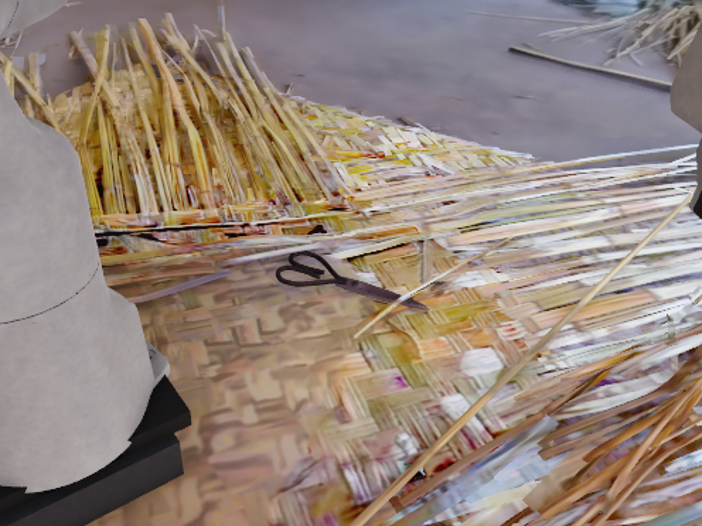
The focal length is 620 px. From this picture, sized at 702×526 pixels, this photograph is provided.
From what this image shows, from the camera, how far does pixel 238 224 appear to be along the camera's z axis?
2.695 ft

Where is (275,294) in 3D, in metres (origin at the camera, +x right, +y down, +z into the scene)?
(-0.086, 0.036, 0.708)

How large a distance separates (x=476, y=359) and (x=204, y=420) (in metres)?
0.281

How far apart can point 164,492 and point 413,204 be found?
53.4 cm

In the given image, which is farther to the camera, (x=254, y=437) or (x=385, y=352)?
(x=385, y=352)

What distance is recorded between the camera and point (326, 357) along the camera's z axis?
0.634m

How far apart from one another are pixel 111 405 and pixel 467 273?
0.459m

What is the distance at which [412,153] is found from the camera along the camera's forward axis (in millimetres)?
1018

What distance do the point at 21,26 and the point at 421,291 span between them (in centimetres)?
49.3

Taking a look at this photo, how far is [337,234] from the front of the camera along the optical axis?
0.831m

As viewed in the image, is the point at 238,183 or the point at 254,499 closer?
the point at 254,499

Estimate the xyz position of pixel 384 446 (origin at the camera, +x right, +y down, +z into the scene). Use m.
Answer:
(0.029, 0.162, 0.553)

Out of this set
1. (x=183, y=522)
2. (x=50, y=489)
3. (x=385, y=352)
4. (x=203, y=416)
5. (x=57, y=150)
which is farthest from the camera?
(x=385, y=352)

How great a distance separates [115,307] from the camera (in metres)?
0.446

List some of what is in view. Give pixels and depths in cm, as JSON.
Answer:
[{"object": "pale reed strip", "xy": [381, 499], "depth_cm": 49.6}, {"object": "dark scissors", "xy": [377, 294], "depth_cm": 72.0}, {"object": "loose brown reed", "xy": [619, 482], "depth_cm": 48.6}, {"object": "bamboo pole", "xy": [524, 53], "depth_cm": 152.8}]

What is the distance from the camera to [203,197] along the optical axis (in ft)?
2.853

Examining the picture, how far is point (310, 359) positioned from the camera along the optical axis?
24.76 inches

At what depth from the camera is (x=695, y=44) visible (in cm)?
35.9
